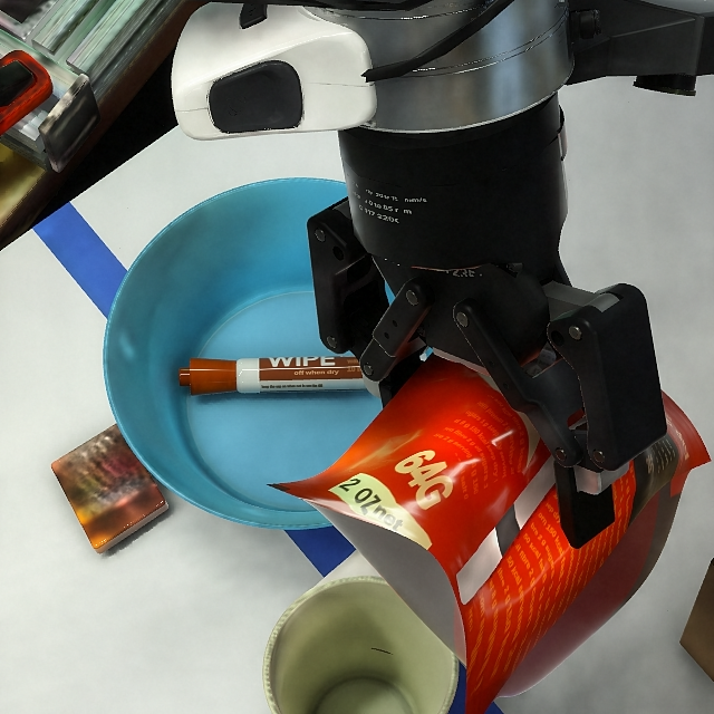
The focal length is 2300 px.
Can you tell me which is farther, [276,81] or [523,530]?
[523,530]

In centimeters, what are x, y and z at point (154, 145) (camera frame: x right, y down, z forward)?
(-10.4, -10.9, 118.2)

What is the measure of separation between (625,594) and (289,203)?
322 mm

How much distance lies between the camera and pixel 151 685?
106.9cm

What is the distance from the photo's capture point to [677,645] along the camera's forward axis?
1075 mm

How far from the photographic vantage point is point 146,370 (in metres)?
1.09

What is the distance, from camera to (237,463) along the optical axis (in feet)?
3.64

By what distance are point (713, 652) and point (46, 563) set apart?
1.035ft

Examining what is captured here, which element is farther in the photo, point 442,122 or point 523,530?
point 523,530

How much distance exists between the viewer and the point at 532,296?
768 mm

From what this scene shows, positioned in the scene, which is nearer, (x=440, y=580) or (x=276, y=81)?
(x=276, y=81)

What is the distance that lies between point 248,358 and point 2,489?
0.439 ft

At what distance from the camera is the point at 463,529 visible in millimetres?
802

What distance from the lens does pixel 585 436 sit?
2.573 feet

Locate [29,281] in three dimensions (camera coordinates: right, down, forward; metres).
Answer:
(-0.164, -0.038, 1.152)

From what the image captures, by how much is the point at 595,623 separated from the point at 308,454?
0.29 meters

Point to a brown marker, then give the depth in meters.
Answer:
(328, 373), 1.109 meters

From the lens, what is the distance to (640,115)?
3.893 feet
